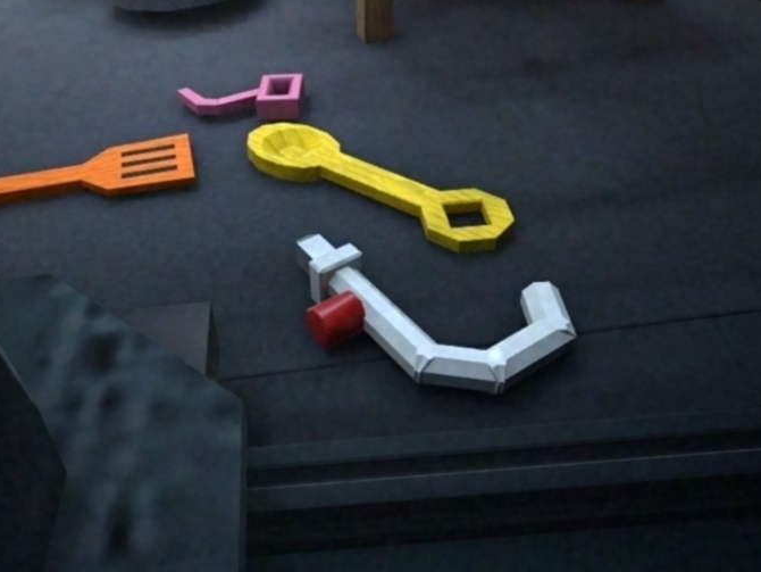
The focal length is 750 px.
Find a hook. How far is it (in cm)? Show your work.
Pixel: (277, 91)
Edges: (179, 100), (304, 96)
Span in pixels = sqrt((304 - 179)^2 + (100 - 96)^2) = 125 px
Real span: about 6.8 cm
Depth = focal length * real span / span in pixels = 750 * 6.8 / 125 = 40.8 cm
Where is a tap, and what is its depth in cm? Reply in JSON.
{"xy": [546, 326], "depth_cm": 23.2}
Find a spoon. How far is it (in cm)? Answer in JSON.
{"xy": [277, 150], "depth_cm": 34.7}
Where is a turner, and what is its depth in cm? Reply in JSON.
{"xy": [147, 162], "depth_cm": 34.3}
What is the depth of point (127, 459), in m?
0.17
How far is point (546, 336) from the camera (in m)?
0.23
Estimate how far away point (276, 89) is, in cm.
39.6
